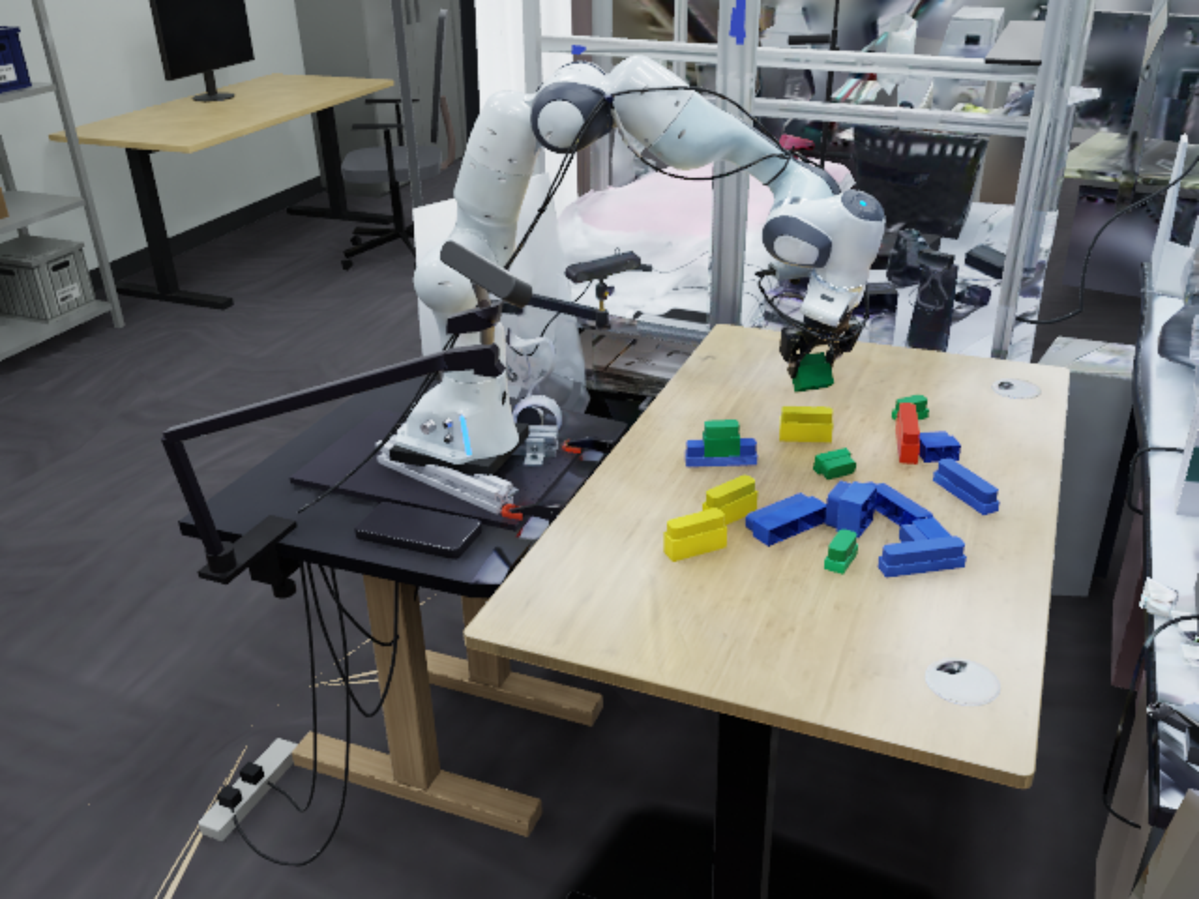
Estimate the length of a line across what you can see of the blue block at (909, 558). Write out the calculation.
True size ≈ 12.8 cm
Edges: (879, 562), (964, 551)
Size in the image = √((964 − 879)² + (562 − 551)²) = 86 px
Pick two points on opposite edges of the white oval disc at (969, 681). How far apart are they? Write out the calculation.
True size ≈ 8.8 cm
Edges: (927, 673), (998, 687)
Size in the image = √((998 − 927)² + (687 − 673)²) = 72 px
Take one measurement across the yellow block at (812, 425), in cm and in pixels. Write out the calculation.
True size ≈ 9.7 cm
Edges: (779, 425), (833, 425)
Size in the image = 833 − 779 = 54 px
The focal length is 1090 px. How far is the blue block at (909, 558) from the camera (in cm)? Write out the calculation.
Depth = focal length × true size / size in the image = 1090 × 12.8 / 86 = 162.2 cm
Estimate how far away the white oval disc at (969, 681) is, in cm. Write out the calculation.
Depth = focal length × true size / size in the image = 1090 × 8.8 / 72 = 133.2 cm
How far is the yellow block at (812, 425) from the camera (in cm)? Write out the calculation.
Depth = focal length × true size / size in the image = 1090 × 9.7 / 54 = 195.8 cm
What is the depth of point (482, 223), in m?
1.79
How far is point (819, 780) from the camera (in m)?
2.28
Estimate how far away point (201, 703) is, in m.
2.54
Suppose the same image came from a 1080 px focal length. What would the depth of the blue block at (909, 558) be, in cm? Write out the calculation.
Depth = focal length × true size / size in the image = 1080 × 12.8 / 86 = 160.7 cm
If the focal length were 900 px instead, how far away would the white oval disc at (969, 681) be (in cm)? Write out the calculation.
Depth = focal length × true size / size in the image = 900 × 8.8 / 72 = 110.0 cm
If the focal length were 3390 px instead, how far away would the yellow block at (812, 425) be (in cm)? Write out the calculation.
Depth = focal length × true size / size in the image = 3390 × 9.7 / 54 = 608.9 cm
